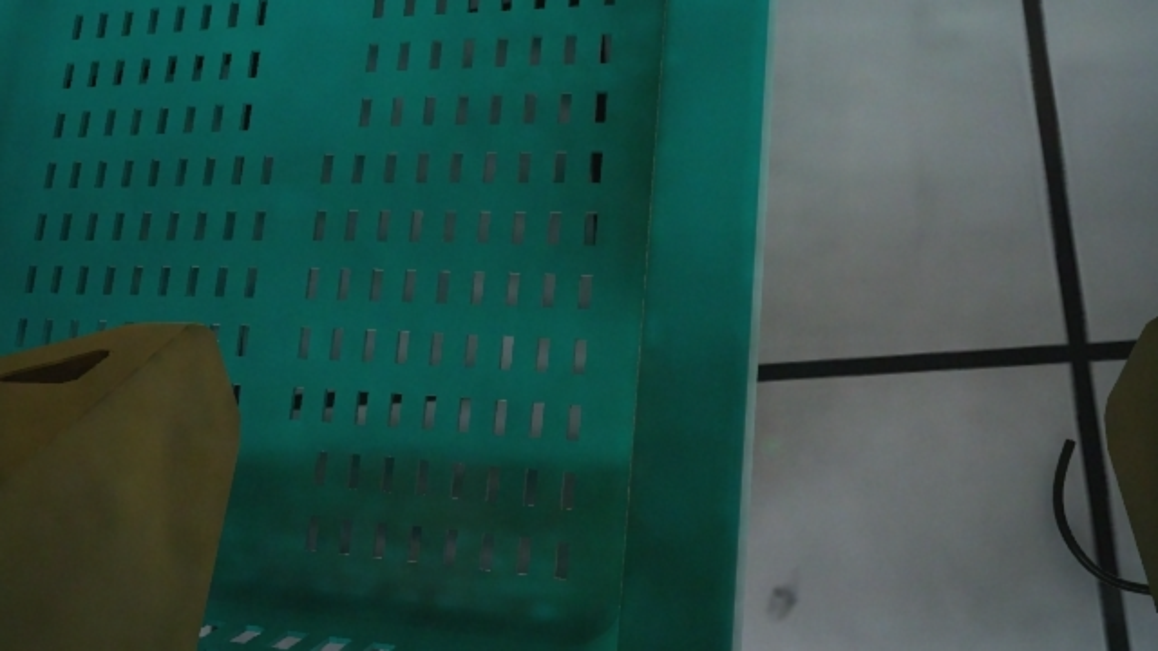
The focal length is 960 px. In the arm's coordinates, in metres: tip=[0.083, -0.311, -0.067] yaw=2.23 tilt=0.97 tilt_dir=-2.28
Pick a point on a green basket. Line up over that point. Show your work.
Green basket: pixel (699, 223)
Spot straight below the gripper: (710, 399)
Offset right in the picture ≈ -0.002 m
Offset up in the picture ≈ 0.020 m
Picture right, in the arm's axes = (cos(yaw), sin(yaw)) = (cos(2.23), sin(2.23)) = (-0.612, 0.790)
Picture up, in the arm's axes = (-sin(yaw), cos(yaw)) = (-0.790, -0.612)
Move = offset right × picture right + offset up × picture up = -0.002 × (-0.612, 0.790) + 0.020 × (-0.790, -0.612) = (-0.015, -0.014) m
New position = tip + move = (0.083, -0.311) + (-0.015, -0.014) = (0.068, -0.325) m
Distance to move = √((-0.015)² + (-0.014)²) = 0.021 m
Lined up before the move (within 0.02 m)? 0.021 ≥ 0.02, so no
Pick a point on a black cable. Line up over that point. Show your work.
Black cable: pixel (1064, 460)
Spot straight below the gripper: (710, 399)
Offset right in the picture ≈ 0.054 m
Offset up in the picture ≈ 0.000 m
Picture right, in the arm's axes = (cos(yaw), sin(yaw)) = (cos(2.23), sin(2.23)) = (-0.612, 0.790)
Picture up, in the arm's axes = (-sin(yaw), cos(yaw)) = (-0.790, -0.612)
Move = offset right × picture right + offset up × picture up = 0.054 × (-0.612, 0.790) + 0.000 × (-0.790, -0.612) = (-0.033, 0.043) m
New position = tip + move = (0.083, -0.311) + (-0.033, 0.043) = (0.050, -0.268) m
Distance to move = √((-0.033)² + 0.043²) = 0.054 m
Lined up before the move (within 0.02 m)? 0.054 ≥ 0.02, so no
